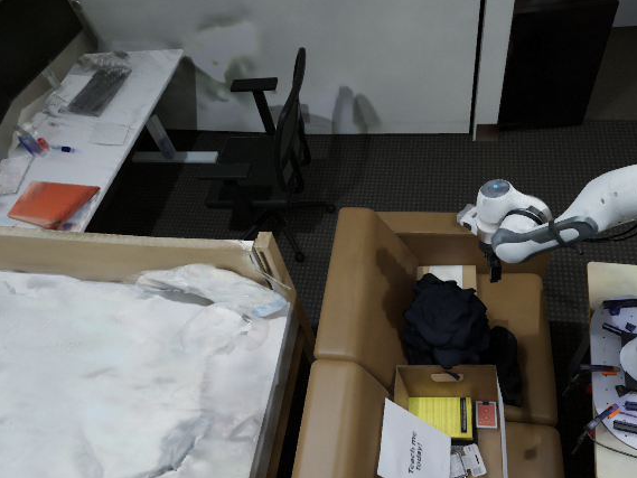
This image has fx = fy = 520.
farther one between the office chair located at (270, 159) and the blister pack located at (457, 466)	The office chair
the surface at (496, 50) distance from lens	2.63 m
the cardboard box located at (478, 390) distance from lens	1.74 m
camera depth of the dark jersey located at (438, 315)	1.65 m
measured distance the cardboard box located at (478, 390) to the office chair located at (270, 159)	1.53 m
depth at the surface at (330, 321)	1.65 m
